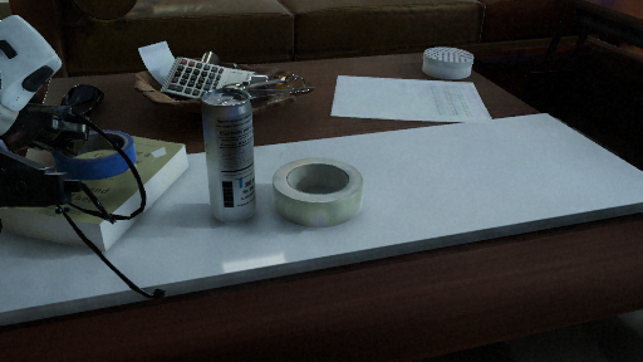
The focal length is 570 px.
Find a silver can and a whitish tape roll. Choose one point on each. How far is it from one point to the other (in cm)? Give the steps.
Silver can: pixel (236, 145), depth ~ 64.1 cm
Whitish tape roll: pixel (312, 205), depth ~ 67.3 cm
Difference across the image ~ 11.0 cm
Depth difference = 67.3 - 64.1 = 3.2 cm
Distance = sqrt(difference across the image**2 + depth difference**2) = sqrt(11.0**2 + 3.2**2) = 11.5 cm
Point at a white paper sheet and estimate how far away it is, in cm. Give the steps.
Pixel: (411, 92)
Opposite edges: (334, 95), (483, 103)
Size in the image = sqrt((483 - 334)**2 + (103 - 95)**2) = 149 px
Actual size ~ 28.0 cm
Depth = focal length * actual size / size in the image = 570 * 28.0 / 149 = 107.1 cm
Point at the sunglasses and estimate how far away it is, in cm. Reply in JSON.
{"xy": [77, 97], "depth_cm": 99.9}
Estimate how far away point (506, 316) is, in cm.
77.4
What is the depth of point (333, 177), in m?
0.758
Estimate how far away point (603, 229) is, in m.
0.745
